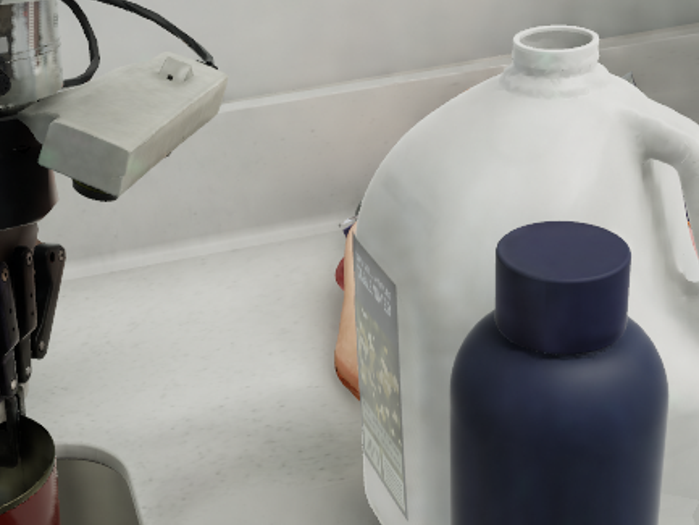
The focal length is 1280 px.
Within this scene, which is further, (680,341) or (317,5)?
(317,5)

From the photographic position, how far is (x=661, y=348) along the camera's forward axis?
0.522m

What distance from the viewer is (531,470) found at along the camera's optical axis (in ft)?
1.371

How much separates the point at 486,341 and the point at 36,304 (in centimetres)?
28.1

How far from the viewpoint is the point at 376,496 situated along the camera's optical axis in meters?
0.616

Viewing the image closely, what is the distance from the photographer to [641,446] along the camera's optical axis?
1.378 ft

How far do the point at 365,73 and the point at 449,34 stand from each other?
0.066 meters

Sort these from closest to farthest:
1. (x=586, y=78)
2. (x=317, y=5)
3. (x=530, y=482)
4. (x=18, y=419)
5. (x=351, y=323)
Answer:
(x=530, y=482) < (x=586, y=78) < (x=18, y=419) < (x=351, y=323) < (x=317, y=5)

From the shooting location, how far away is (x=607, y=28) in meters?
0.954

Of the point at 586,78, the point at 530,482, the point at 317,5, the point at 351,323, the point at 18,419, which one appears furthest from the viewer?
the point at 317,5

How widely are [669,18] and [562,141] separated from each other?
0.512 m

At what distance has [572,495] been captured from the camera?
0.419 meters

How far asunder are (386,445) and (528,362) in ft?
0.581

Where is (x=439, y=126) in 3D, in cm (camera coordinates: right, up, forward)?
(3.7, 5.6, 53.1)

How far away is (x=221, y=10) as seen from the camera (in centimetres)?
85.5

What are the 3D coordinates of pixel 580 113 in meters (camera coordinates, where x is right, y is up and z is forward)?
(0.089, 0.057, 0.503)

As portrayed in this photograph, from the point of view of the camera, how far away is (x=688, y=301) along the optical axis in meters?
0.537

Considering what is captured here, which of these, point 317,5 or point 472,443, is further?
point 317,5

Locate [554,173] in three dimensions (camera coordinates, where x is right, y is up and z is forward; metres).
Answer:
(0.077, 0.033, 0.491)

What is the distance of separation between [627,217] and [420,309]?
8.7 cm

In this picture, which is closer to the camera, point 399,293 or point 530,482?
point 530,482

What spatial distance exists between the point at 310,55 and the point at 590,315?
519 millimetres

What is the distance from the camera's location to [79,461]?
0.729m
